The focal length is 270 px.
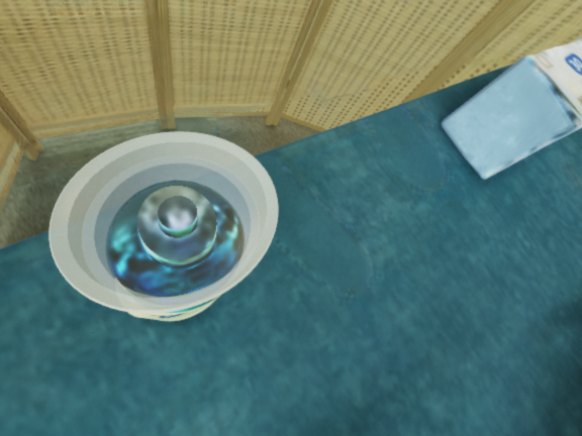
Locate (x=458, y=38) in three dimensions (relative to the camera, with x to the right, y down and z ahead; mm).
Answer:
(506, -558, 905)

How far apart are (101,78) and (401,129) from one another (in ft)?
2.945

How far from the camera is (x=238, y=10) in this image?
76.6 centimetres

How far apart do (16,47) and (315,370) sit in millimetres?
972

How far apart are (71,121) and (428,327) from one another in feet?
3.761

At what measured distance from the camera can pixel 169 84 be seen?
89.6 cm

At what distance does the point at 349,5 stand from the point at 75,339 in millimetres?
1045

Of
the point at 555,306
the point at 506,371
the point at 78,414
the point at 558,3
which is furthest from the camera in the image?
the point at 558,3

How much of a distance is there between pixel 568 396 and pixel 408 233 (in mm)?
213

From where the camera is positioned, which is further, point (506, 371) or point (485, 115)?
point (485, 115)

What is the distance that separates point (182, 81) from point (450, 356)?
3.417 feet

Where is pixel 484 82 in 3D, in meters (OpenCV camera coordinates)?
(0.299, -0.216, 0.467)

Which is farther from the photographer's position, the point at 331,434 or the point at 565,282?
the point at 565,282

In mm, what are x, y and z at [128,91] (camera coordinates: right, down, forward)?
(-562, -435, 849)

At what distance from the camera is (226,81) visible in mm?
977

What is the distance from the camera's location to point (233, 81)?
989mm

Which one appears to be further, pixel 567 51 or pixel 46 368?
pixel 567 51

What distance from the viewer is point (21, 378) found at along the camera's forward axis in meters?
0.144

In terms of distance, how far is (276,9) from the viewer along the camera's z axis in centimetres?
80.4

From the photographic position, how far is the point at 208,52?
850 millimetres

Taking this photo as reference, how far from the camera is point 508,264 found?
334mm

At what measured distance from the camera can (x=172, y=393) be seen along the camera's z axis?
0.172m

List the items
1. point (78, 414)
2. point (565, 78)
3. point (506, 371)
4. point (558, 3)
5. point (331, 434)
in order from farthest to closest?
point (558, 3) > point (565, 78) > point (506, 371) > point (331, 434) > point (78, 414)
